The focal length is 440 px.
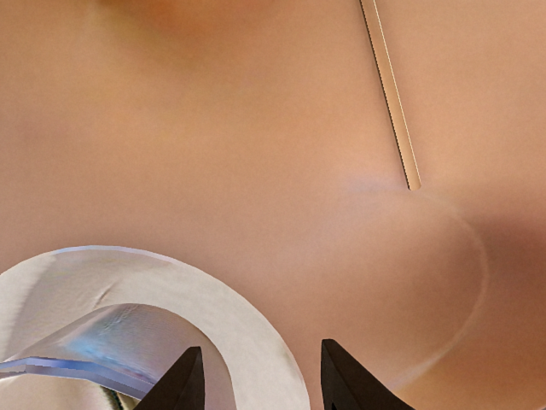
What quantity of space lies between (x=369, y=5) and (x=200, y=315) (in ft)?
0.503

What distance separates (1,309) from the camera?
196 mm

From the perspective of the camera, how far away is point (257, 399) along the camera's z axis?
0.214 metres

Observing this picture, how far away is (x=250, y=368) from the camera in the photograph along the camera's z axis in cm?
20.9

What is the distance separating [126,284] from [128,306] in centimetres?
1.1

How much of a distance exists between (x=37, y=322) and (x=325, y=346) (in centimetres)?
16.8

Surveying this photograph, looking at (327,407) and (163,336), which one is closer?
(327,407)

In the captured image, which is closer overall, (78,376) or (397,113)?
(78,376)

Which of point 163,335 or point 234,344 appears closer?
point 163,335

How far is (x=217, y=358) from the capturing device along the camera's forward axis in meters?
0.199

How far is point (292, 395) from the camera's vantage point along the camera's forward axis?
0.192 metres

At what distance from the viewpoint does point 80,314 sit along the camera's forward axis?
0.217 m

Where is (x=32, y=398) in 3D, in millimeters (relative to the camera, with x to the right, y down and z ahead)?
(-115, 93, 208)

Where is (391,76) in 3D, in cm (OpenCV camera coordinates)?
(4.7, -5.1, 17.4)

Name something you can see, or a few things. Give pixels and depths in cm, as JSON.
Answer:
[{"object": "wooden chopstick", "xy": [374, 38], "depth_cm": 17.0}]

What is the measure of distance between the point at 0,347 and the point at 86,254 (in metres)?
0.080

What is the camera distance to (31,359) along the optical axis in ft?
0.456

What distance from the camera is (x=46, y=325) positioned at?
0.214 m
